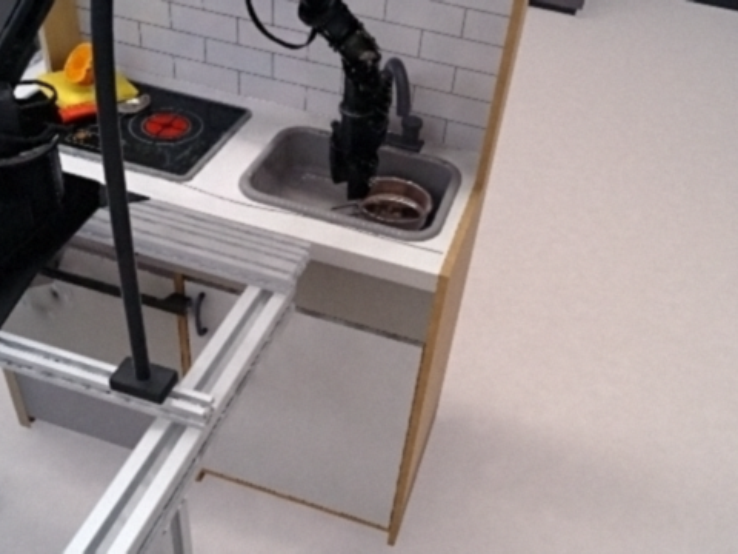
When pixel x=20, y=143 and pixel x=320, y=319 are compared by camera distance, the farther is pixel x=320, y=319.
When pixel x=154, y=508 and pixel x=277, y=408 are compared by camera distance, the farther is pixel x=277, y=408.
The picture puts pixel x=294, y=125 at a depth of 101.9 centimetres.
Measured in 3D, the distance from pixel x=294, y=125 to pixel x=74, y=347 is 43.8 centimetres.
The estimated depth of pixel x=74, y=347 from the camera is 108.4 centimetres.
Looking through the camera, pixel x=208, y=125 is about 99.1 centimetres away.
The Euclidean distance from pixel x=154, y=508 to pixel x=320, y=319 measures 39.6 centimetres.
